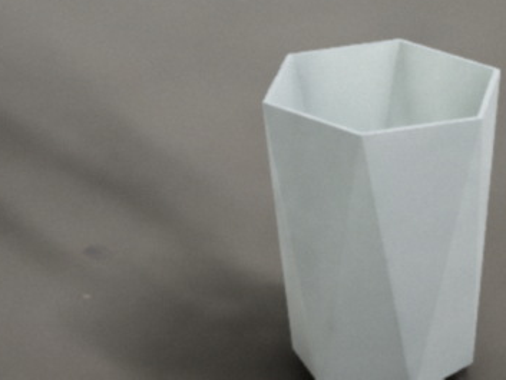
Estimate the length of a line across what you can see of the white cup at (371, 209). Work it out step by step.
Real size ≈ 7.3 cm
Edge pixels: (275, 209), (487, 209)
Apparent size = 487 − 275 = 212 px
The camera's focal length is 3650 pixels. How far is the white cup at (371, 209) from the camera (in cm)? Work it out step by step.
Distance = focal length × real size ÷ apparent size = 3650 × 7.3 ÷ 212 = 125.7 cm
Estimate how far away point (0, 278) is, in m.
1.371
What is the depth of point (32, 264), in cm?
138.3
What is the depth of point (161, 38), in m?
1.602
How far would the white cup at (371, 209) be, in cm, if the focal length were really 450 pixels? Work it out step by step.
Distance = focal length × real size ÷ apparent size = 450 × 7.3 ÷ 212 = 15.5 cm
